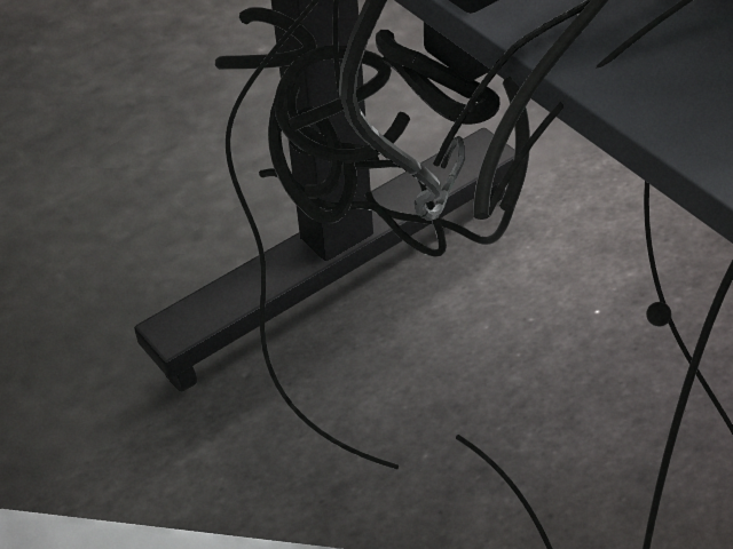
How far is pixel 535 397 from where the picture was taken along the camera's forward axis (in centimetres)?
169.6

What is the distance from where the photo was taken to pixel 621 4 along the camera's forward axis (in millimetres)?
745

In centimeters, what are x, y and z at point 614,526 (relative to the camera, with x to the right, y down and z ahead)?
(28.8, 29.3, 156.2)

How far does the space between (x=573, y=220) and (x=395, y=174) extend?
27.3cm

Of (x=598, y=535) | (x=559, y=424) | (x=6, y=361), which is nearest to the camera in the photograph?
(x=598, y=535)

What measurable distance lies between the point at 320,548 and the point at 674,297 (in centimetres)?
64.2

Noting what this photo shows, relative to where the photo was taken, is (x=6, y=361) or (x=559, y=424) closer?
(x=559, y=424)

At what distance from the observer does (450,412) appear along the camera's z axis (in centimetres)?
168.6

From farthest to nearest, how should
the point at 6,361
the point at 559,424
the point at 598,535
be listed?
the point at 6,361
the point at 559,424
the point at 598,535

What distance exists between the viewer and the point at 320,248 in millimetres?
1734

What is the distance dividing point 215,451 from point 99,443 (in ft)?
0.488

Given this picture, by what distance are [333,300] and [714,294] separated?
0.510 m

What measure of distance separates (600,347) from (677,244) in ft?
0.729

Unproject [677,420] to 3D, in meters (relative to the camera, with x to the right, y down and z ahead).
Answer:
(0.159, 0.075, 0.688)

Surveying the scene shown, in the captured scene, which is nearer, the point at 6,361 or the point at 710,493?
the point at 710,493

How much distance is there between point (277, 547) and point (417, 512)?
0.214m

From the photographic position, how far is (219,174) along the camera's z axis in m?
2.009

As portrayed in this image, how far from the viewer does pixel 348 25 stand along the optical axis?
151.5cm

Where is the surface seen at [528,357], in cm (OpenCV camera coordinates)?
(21.0, 10.7, 174.1)

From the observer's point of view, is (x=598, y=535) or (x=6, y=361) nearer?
(x=598, y=535)

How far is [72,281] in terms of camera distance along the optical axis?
1871 millimetres

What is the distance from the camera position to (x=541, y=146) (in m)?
2.018

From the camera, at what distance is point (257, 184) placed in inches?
78.34
